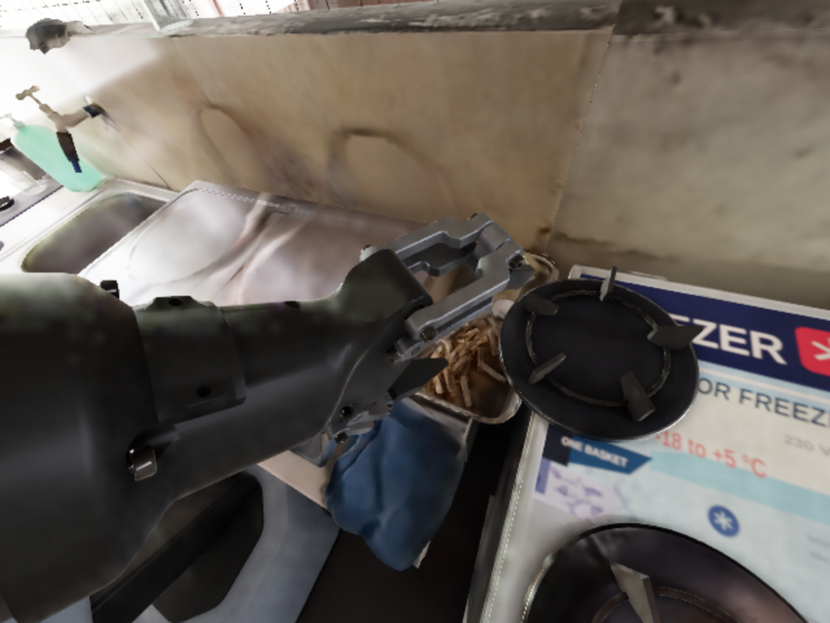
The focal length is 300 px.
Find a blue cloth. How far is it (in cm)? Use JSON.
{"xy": [418, 460], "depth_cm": 39.9}
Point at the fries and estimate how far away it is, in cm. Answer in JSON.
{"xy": [464, 349], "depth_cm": 44.7}
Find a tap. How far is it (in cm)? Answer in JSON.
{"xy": [78, 113], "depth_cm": 69.2}
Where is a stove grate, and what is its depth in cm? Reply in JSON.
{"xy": [665, 334], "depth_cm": 31.4}
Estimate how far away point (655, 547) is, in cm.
25.1
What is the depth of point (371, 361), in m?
0.110
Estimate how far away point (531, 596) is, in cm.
24.9
